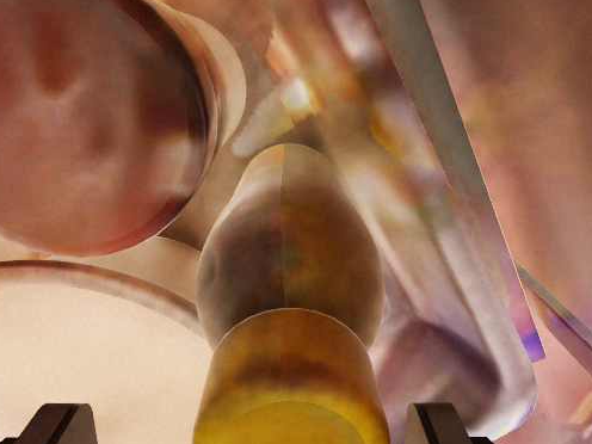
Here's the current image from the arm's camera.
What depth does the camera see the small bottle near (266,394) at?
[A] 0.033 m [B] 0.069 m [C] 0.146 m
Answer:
[B] 0.069 m
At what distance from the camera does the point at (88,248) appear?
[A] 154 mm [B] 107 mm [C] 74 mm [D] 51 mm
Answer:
[B] 107 mm
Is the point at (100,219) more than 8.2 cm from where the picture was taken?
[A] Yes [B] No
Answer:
[A] Yes
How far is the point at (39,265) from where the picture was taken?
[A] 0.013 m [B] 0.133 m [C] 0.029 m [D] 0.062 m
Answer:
[B] 0.133 m
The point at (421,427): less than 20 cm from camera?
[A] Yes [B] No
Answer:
[A] Yes
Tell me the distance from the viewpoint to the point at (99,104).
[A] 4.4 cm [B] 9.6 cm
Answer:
[B] 9.6 cm
